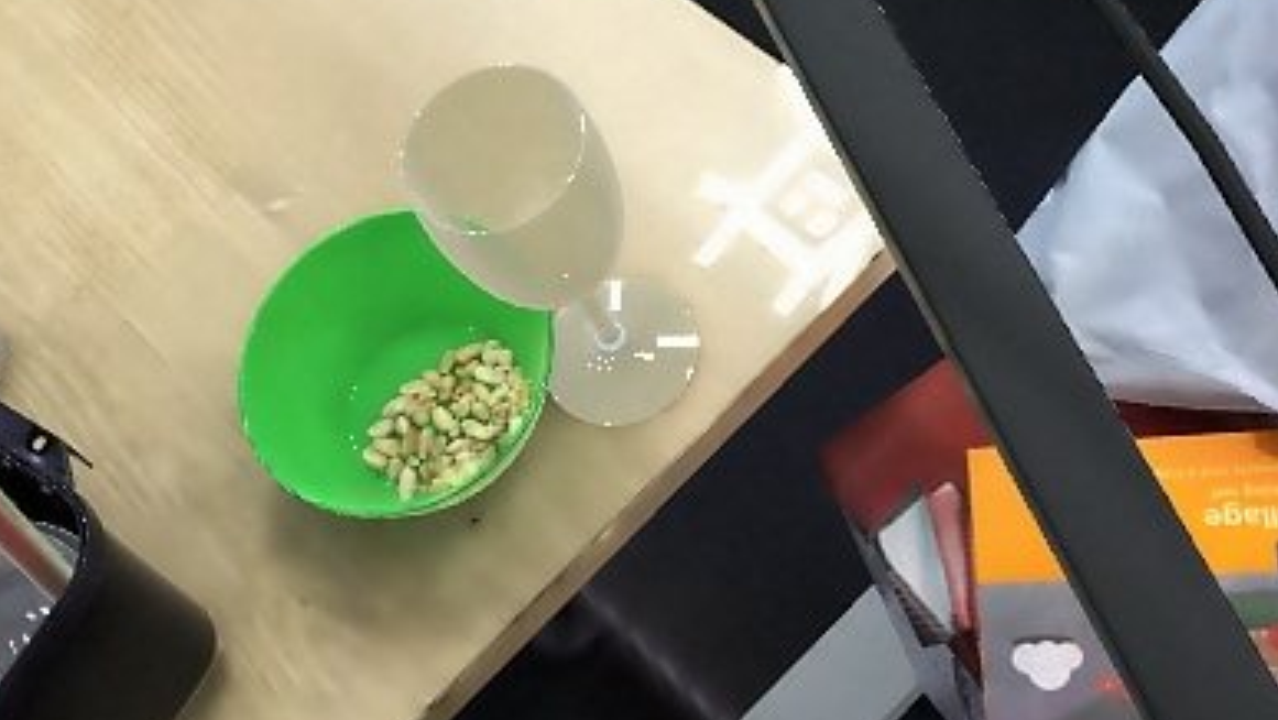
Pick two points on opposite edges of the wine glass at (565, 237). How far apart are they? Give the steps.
True size ≈ 6.7 cm
Opposite edges: (487, 290), (623, 199)
Size in pixels = √((623 - 487)² + (290 - 199)²) = 164 px
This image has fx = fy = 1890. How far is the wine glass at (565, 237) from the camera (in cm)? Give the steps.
Distance = focal length × true size / size in pixels = 1890 × 6.7 / 164 = 77.2 cm
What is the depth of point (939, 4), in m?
1.801
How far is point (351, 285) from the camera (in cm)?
94.9
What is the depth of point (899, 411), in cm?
105.8
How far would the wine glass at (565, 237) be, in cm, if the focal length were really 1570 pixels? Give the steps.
Distance = focal length × true size / size in pixels = 1570 × 6.7 / 164 = 64.1 cm
